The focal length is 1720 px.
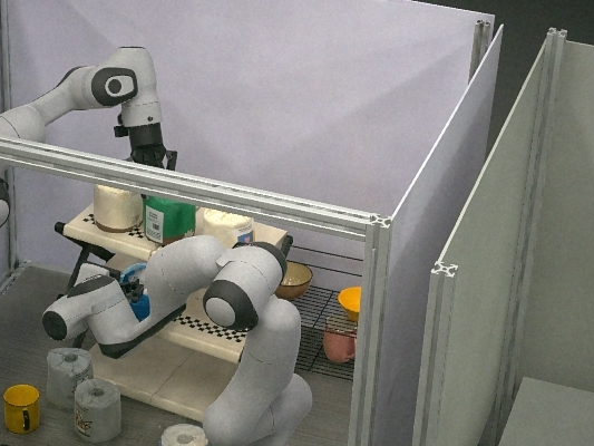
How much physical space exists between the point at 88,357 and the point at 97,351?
0.167 meters

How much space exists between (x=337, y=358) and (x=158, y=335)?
0.513 metres

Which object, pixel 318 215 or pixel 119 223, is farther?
pixel 119 223

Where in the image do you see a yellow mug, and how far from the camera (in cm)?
(19,414), 401.7 cm

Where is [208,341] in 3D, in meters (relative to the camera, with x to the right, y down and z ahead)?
(-0.206, 0.277, 4.012)

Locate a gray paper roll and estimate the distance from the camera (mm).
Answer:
(94, 399), 3989 mm

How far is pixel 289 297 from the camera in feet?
14.087

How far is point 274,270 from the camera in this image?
11.277 feet

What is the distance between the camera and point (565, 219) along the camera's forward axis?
13.514 feet

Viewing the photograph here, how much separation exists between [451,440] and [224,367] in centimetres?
75.4

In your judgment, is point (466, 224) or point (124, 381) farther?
point (124, 381)

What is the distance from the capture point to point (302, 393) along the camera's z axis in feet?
11.895

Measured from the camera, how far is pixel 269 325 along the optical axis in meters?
3.410

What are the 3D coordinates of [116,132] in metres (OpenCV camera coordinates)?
(-0.415, -0.209, 3.946)

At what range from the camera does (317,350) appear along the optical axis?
4.399 meters

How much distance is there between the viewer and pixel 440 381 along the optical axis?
3.103 m

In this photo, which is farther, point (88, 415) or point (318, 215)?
point (88, 415)

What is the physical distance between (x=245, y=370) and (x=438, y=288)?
0.626 metres

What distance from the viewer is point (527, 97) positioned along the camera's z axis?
3.764 metres
